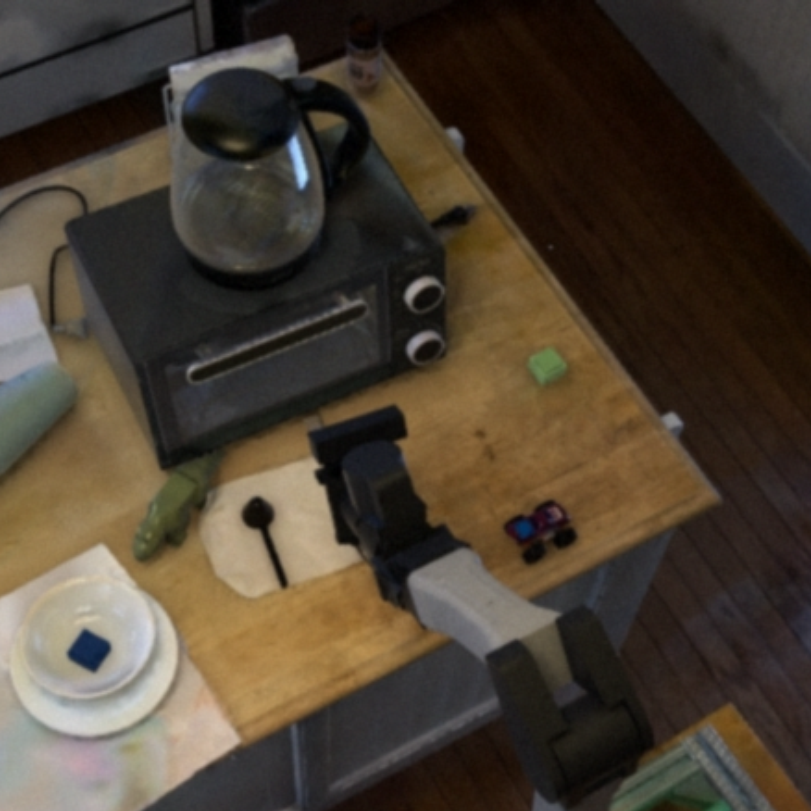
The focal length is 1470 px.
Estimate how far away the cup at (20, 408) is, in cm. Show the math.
Actual size ≈ 7.1 cm
Edges: (1, 385), (42, 434)
Size in the image = sqrt((42 - 1)^2 + (434 - 385)^2) = 64 px
Depth = focal length * actual size / size in the image = 1470 * 7.1 / 64 = 163.1 cm
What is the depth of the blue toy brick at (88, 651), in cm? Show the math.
Actual size ≈ 3.7 cm
Edges: (79, 666), (98, 636)
Size in the image = sqrt((98 - 79)^2 + (666 - 636)^2) = 36 px
Depth = focal length * actual size / size in the image = 1470 * 3.7 / 36 = 151.1 cm
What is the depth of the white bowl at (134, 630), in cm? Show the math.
Actual size ≈ 13.9 cm
Edges: (20, 636), (155, 636)
Size in the image = 155 - 20 = 135 px
Depth = focal length * actual size / size in the image = 1470 * 13.9 / 135 = 151.4 cm
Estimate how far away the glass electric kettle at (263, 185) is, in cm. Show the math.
Actual size ≈ 22.4 cm
Edges: (242, 290), (285, 78)
Size in the image = sqrt((285 - 242)^2 + (290 - 78)^2) = 216 px
Depth = focal length * actual size / size in the image = 1470 * 22.4 / 216 = 152.4 cm
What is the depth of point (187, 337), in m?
1.512
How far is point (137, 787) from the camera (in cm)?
149.0
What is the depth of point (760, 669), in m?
2.554
